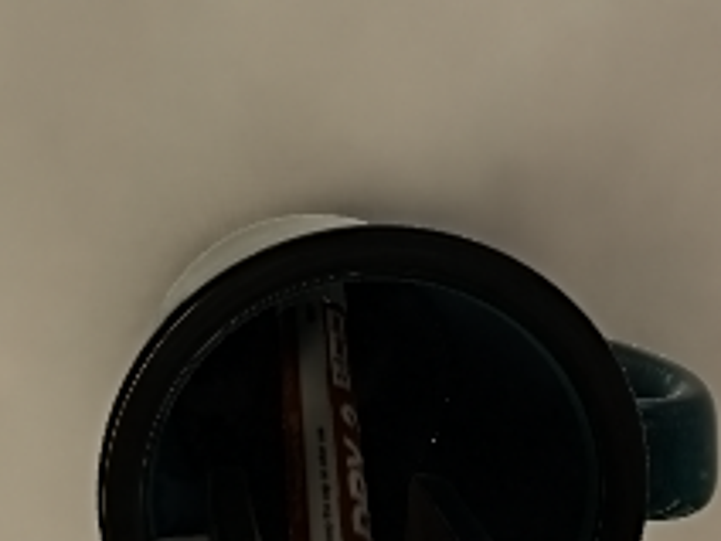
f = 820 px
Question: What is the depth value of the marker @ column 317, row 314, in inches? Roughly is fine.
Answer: 8 in.

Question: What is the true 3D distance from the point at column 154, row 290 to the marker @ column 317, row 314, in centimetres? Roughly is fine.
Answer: 6 cm.

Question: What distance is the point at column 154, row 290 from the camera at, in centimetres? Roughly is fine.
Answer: 23 cm.

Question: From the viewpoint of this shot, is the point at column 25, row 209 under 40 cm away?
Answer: Yep.

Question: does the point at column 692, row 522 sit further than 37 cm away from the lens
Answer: Nope.

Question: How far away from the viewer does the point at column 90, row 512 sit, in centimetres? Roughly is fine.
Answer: 24 cm.

